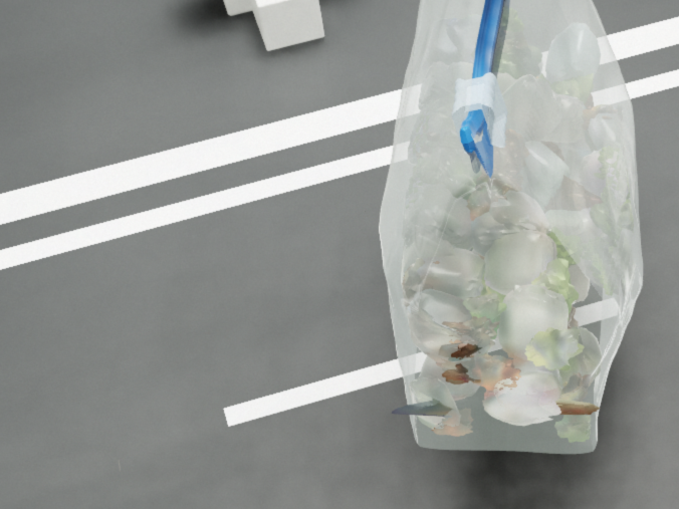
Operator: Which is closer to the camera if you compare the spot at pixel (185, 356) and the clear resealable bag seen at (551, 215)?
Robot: clear resealable bag seen at (551, 215)
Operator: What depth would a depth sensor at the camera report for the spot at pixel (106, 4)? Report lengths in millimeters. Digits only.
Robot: 672
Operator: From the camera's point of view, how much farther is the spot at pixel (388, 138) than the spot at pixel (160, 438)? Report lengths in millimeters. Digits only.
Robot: 102
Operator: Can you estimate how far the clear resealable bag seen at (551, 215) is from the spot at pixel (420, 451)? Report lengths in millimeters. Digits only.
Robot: 141
